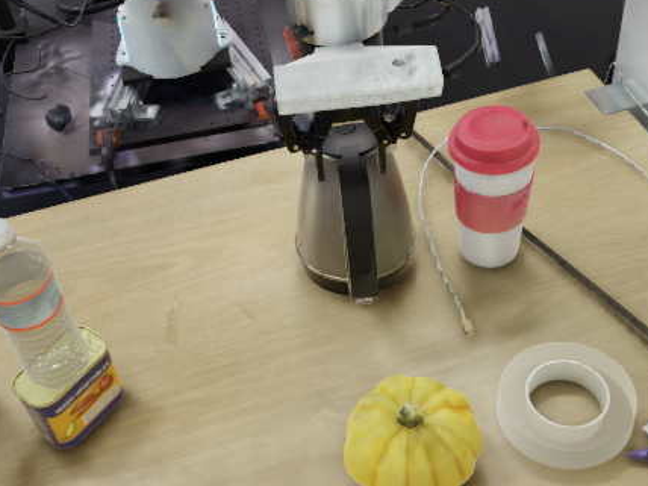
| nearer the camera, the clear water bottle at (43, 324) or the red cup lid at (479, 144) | The clear water bottle |
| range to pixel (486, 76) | 269 cm |
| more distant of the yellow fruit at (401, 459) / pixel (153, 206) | Pixel (153, 206) |
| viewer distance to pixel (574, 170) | 115 cm |
